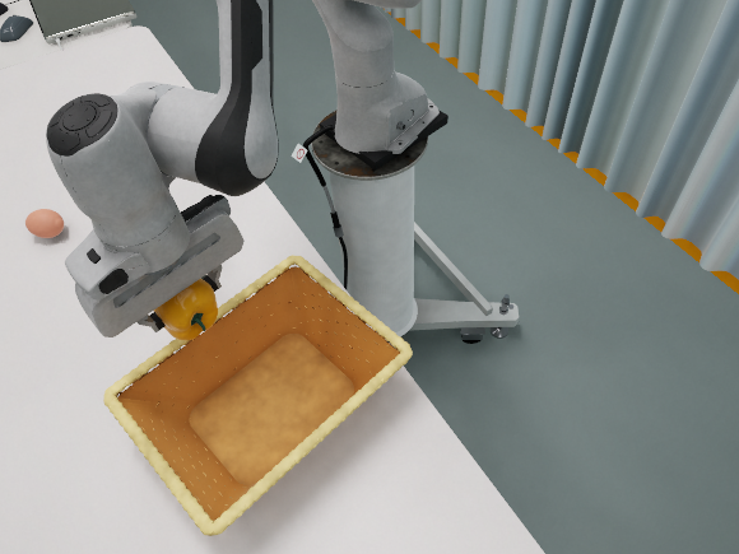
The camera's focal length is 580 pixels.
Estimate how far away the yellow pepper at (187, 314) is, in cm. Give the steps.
Physical span ~ 7.4 cm
Edge pixels: (166, 329), (215, 296)
Span in pixels = sqrt((215 - 166)**2 + (329 - 296)**2) = 59 px
Depth = focal length * physical span / span in pixels = 580 * 7.4 / 59 = 72.7 cm
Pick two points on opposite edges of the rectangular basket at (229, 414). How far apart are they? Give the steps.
Physical span ~ 33.1 cm
Edge pixels: (154, 470), (347, 293)
Span in pixels = sqrt((347 - 154)**2 + (470 - 293)**2) = 262 px
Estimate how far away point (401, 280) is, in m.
1.475
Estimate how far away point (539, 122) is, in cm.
233.8
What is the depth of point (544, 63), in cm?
212.2
